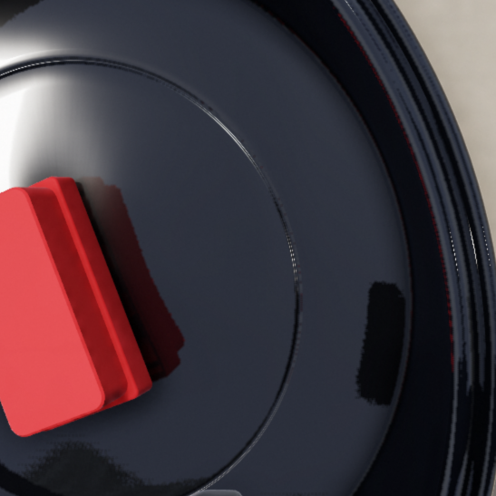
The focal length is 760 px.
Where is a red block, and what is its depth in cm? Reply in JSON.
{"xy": [60, 304], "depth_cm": 11.5}
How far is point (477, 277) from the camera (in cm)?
7.9
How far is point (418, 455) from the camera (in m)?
0.098
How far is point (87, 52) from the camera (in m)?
0.128
